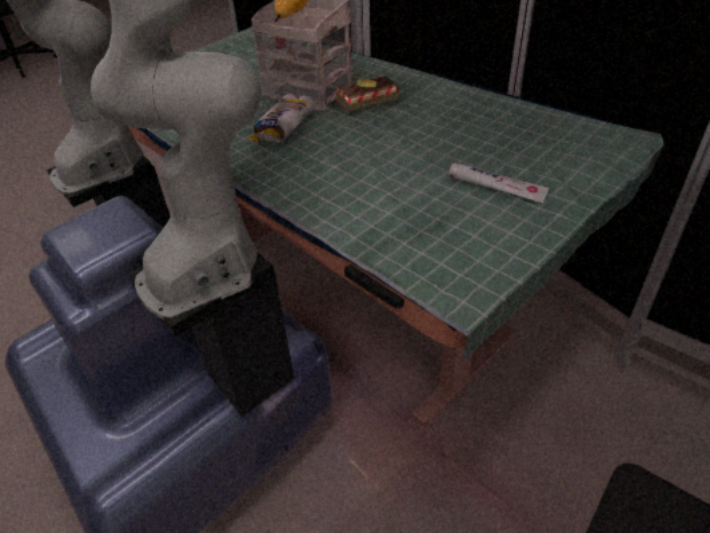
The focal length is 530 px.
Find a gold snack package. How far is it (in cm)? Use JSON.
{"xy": [379, 95], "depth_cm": 138.1}
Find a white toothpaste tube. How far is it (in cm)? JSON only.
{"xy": [522, 187], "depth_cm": 103.5}
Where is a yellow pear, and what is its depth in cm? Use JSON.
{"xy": [286, 6], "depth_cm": 119.4}
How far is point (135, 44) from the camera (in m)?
0.694
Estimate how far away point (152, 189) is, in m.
1.331
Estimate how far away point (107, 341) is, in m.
1.043
